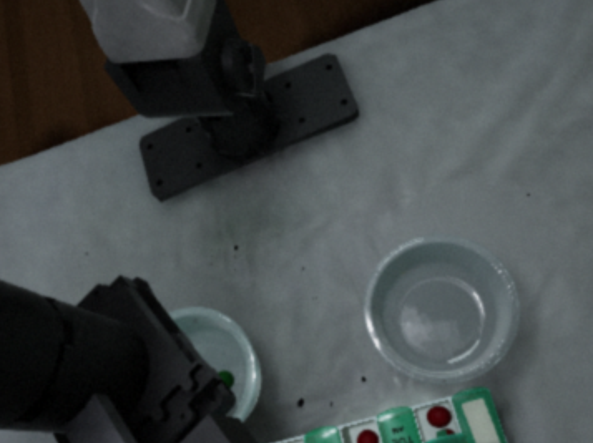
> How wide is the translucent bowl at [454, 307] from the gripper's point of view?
I'd estimate 104 mm.
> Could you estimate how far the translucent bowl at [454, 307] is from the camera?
The camera is 384 mm from the translucent bowl at [454, 307].
